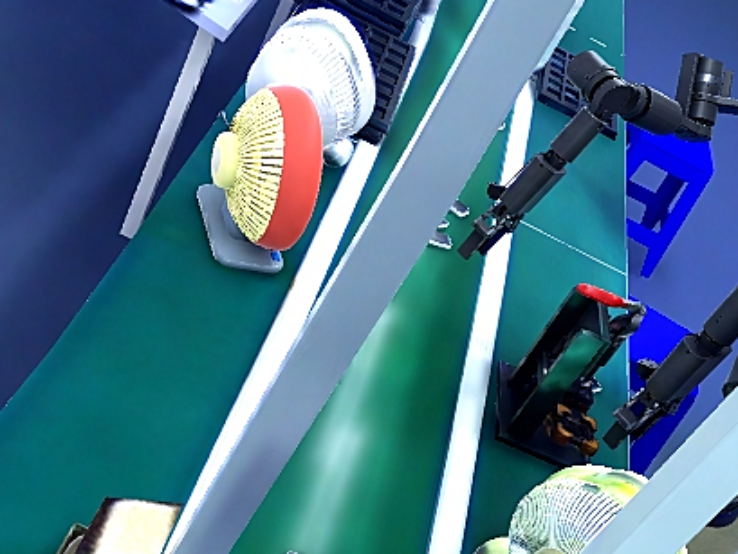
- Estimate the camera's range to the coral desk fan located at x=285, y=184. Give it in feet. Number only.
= 5.1
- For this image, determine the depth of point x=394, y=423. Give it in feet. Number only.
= 5.1
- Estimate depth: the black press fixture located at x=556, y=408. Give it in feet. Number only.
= 5.6
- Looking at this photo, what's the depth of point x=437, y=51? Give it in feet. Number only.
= 8.7
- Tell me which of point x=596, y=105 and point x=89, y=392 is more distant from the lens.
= point x=596, y=105
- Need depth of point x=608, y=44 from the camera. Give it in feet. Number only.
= 10.7
